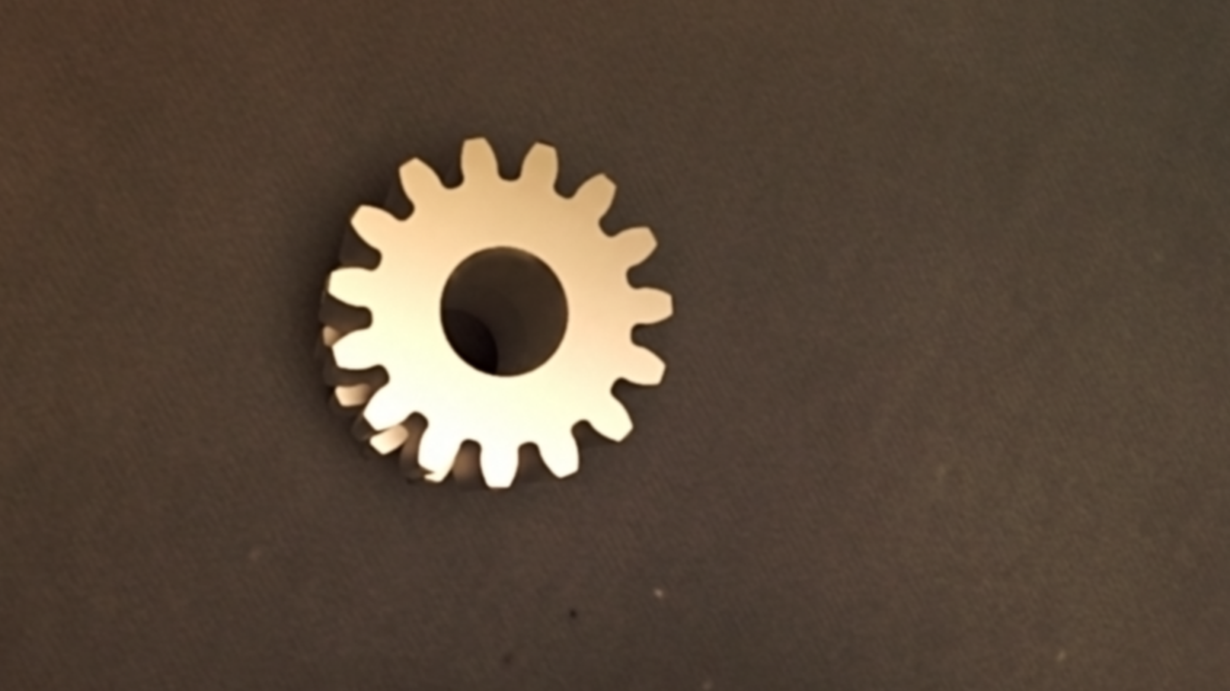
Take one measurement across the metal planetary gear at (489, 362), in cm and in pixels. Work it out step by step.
Actual size ≈ 3.9 cm
Endpoints: (474, 492), (513, 174)
Size in the image = √((513 − 474)² + (492 − 174)²) = 320 px
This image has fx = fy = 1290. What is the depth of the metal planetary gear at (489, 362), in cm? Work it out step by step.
Depth = focal length × actual size / size in the image = 1290 × 3.9 / 320 = 15.7 cm
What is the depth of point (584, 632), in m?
0.208
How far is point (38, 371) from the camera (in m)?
0.193
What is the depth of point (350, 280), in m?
0.151
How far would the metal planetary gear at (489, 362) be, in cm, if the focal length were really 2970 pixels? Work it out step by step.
Depth = focal length × actual size / size in the image = 2970 × 3.9 / 320 = 36.2 cm
